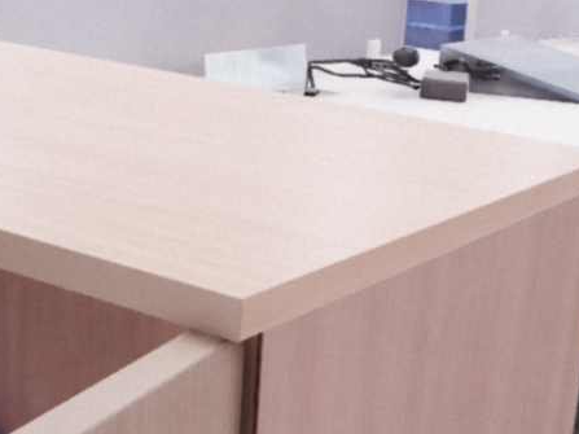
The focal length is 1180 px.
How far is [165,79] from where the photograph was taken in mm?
931

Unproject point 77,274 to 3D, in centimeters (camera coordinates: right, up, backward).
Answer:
(-8.6, -2.3, -48.5)

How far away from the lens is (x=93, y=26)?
62.71 inches

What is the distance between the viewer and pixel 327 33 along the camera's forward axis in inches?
81.13

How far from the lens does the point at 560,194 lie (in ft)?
2.281

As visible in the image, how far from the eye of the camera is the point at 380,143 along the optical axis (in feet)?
2.445

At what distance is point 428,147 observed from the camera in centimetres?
74.4

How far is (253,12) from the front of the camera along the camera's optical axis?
187.4 cm

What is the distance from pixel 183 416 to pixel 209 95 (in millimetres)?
478

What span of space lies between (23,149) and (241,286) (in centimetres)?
24.9

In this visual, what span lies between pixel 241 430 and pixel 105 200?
148 millimetres

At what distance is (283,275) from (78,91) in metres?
0.424

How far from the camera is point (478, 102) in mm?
1889

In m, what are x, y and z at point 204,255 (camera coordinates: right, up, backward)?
(-0.035, -0.016, -0.488)
